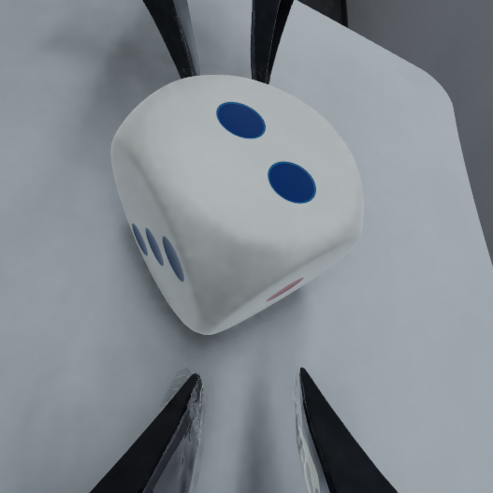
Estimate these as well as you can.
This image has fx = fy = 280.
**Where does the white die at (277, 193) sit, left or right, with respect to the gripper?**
right

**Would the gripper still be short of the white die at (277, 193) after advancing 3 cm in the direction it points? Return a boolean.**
False

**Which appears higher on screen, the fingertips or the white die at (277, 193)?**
The white die at (277, 193)

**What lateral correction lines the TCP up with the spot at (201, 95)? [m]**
left 0.014

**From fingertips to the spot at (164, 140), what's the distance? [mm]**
86

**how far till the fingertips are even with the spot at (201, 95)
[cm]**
4.0

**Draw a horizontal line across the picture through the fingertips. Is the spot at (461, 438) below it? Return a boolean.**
True

